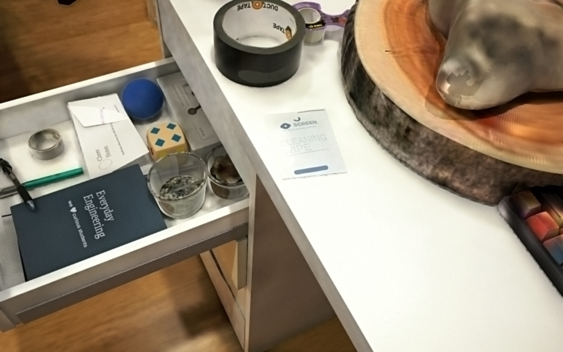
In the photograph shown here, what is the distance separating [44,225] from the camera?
70.8 centimetres

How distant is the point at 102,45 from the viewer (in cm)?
170.6

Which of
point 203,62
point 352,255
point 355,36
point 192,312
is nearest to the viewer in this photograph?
point 352,255

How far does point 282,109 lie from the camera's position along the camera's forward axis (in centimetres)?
55.9

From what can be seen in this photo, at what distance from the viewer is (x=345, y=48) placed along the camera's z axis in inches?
22.75

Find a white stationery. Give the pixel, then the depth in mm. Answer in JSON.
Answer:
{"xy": [120, 140], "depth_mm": 799}

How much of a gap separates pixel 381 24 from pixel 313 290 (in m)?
0.593

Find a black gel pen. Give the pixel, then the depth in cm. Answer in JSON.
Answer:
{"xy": [4, 168], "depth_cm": 76.9}

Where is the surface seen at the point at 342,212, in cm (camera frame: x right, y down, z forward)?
(5.6, 3.3, 48.7)

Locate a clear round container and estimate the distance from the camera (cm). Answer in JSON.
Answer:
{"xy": [173, 163], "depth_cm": 76.3}

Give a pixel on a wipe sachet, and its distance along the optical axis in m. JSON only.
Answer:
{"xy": [313, 132], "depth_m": 0.538}

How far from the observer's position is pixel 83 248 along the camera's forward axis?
27.13 inches

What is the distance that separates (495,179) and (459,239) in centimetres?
6.2

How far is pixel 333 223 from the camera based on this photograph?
1.574 ft

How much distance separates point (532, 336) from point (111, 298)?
0.983 meters

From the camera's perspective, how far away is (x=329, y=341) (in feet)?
3.871

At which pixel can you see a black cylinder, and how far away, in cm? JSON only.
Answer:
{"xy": [253, 12], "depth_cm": 59.7}

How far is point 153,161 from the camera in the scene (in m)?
0.817

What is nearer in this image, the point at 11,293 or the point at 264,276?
the point at 11,293

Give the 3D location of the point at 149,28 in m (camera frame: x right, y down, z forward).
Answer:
(-0.437, -0.488, 1.773)

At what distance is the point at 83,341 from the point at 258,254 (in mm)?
583

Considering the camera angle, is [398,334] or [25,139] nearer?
[398,334]
